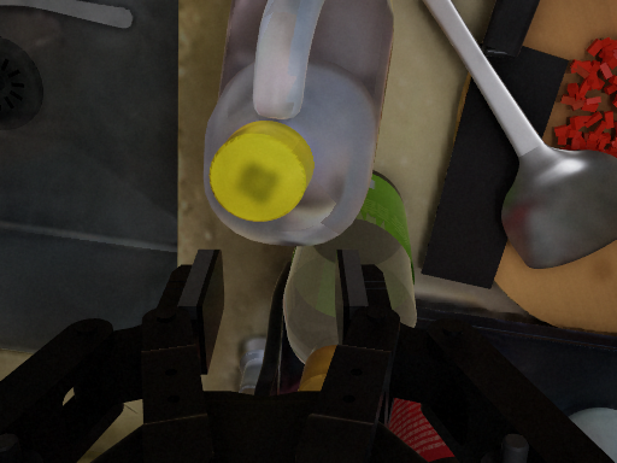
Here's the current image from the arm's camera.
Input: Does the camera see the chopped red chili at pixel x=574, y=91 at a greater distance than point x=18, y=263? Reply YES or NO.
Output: NO.
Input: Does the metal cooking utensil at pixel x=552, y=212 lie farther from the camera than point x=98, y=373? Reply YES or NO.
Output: YES.
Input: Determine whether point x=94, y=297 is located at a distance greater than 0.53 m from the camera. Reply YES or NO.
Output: YES.
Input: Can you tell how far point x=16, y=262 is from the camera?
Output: Approx. 77.3 cm.
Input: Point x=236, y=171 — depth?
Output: Approx. 24.8 cm.
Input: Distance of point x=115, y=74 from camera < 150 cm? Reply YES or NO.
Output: YES.
